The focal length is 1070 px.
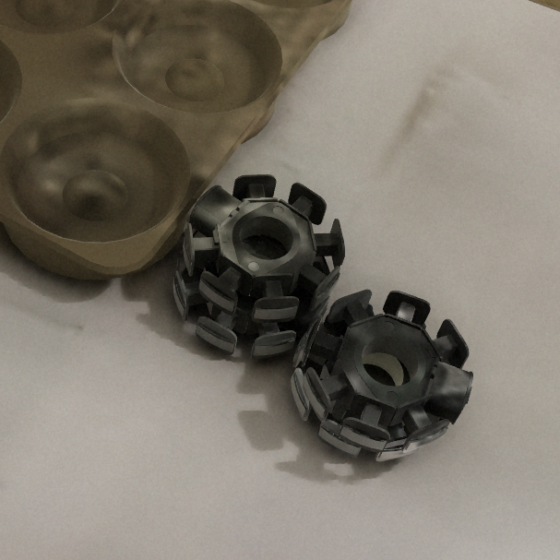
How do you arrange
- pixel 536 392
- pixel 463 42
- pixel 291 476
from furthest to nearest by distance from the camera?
pixel 463 42 → pixel 536 392 → pixel 291 476

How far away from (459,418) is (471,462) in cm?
2.6

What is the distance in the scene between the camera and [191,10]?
0.696 m

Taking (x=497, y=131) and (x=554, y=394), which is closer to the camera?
(x=554, y=394)

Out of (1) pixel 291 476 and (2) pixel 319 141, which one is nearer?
(1) pixel 291 476

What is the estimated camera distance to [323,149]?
2.216ft

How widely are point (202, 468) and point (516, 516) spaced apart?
0.534 feet

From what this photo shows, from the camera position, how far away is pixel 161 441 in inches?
21.53

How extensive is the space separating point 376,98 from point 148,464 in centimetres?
30.2

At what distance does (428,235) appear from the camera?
0.649 meters

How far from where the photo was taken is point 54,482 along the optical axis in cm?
52.6

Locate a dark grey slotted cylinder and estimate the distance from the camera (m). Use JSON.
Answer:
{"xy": [216, 223], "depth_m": 0.576}

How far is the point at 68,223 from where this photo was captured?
1.982 feet

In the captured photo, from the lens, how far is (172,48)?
695mm

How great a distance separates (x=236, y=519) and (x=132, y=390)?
0.289 ft

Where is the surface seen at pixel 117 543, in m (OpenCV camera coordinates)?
(-0.078, 0.126, 0.513)

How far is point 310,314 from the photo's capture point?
1.894 ft

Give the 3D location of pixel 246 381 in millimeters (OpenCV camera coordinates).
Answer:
(-18, 54, 574)
